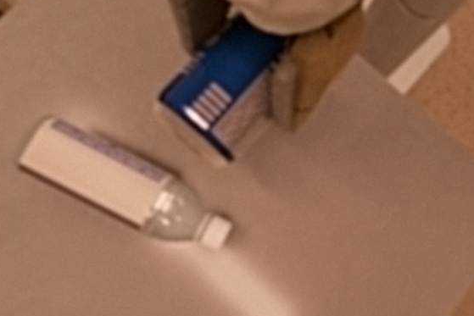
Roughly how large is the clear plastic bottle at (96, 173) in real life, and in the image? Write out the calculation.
Real size ≈ 17.6 cm
Edges: (23, 136), (206, 230)
Size in the image = √((206 − 23)² + (230 − 136)²) = 206 px
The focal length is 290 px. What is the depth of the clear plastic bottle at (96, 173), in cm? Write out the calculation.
Depth = focal length × real size / size in the image = 290 × 17.6 / 206 = 24.8 cm
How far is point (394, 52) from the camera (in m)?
0.688
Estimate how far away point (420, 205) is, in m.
0.332
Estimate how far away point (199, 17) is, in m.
0.156
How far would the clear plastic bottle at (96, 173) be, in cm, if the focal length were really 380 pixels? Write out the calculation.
Depth = focal length × real size / size in the image = 380 × 17.6 / 206 = 32.5 cm
